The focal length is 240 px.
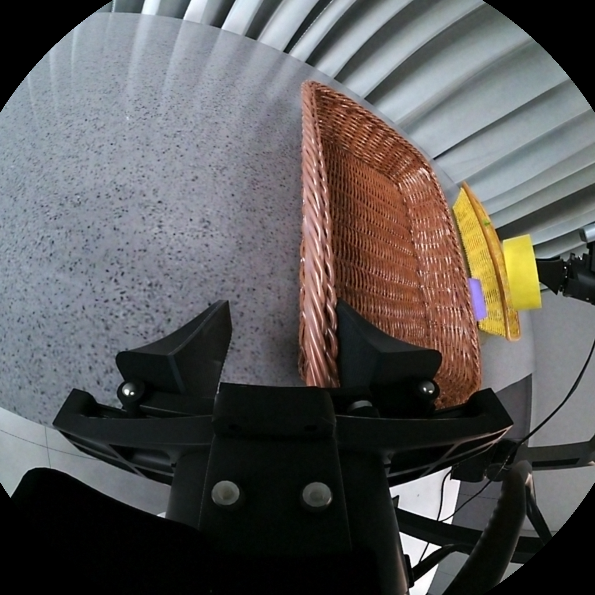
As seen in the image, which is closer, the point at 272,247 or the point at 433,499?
the point at 272,247

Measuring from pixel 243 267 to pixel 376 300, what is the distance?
122 millimetres

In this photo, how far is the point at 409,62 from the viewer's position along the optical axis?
0.356m

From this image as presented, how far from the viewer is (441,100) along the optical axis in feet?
1.368

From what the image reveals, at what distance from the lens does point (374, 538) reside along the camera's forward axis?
0.025 metres

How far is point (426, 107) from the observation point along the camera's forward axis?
1.476 ft

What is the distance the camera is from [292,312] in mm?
182

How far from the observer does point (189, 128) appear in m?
0.172

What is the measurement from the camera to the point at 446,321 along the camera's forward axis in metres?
0.243

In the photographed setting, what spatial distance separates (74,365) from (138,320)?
53 millimetres

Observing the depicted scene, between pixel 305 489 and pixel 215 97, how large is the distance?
1.052 ft

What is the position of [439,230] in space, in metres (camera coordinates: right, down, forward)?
(0.185, -0.087, 0.269)

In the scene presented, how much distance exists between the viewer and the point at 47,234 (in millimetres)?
96

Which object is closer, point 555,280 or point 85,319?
point 85,319

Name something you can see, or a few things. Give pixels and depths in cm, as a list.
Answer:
- yellow tape roll (524, 298): 22.4 cm
- yellow wicker basket (460, 206): 46.2 cm
- brown wicker basket (407, 292): 24.8 cm

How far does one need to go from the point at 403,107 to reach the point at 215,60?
452 mm

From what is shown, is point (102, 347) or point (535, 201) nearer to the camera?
point (102, 347)

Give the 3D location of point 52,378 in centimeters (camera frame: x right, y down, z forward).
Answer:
(-14.5, 4.8, 8.4)
